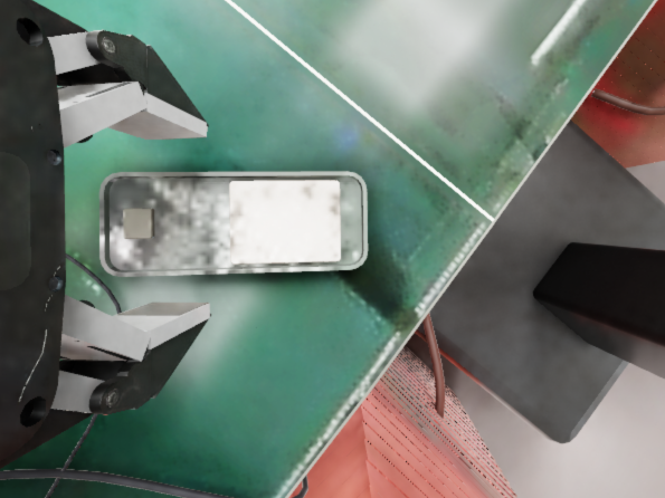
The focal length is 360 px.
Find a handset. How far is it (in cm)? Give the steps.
Location: (162, 226)
Edge pixels: (99, 224), (367, 223)
Span in pixels = √((367 − 99)² + (224 − 223)²) = 268 px
Real span ≈ 12.2 cm
Distance = focal length × real span ÷ span in pixels = 360 × 12.2 ÷ 268 = 16.4 cm
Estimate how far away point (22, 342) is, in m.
0.062
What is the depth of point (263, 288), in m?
0.179
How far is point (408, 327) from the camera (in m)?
0.186
